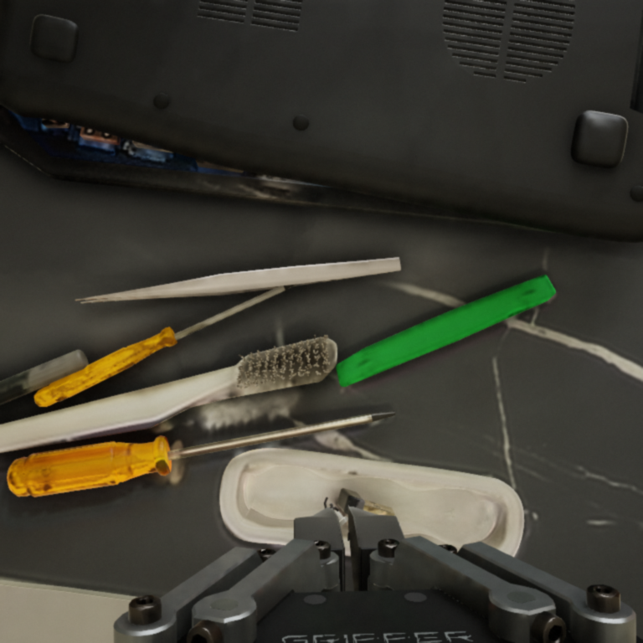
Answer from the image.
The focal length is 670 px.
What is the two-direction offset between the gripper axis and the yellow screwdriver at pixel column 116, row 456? Shift 7.7 cm left and 1.8 cm up.
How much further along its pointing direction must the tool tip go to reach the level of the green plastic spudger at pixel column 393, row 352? 2.3 cm forward.
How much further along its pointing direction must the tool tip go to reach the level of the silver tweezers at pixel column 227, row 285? 1.9 cm forward.
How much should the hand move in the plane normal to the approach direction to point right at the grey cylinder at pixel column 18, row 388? It's 11.3 cm left and 4.1 cm up in the gripper's frame.
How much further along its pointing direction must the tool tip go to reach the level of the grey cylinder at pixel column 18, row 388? 1.6 cm forward.
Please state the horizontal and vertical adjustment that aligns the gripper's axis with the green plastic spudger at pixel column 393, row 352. You'd move 2.2 cm right and 5.4 cm up.
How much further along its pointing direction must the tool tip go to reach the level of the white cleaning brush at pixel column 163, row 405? 1.8 cm forward.
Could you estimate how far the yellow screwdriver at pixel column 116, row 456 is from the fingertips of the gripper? Something like 7.9 cm.
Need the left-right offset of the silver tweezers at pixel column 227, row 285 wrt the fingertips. Probably 3.9 cm left.
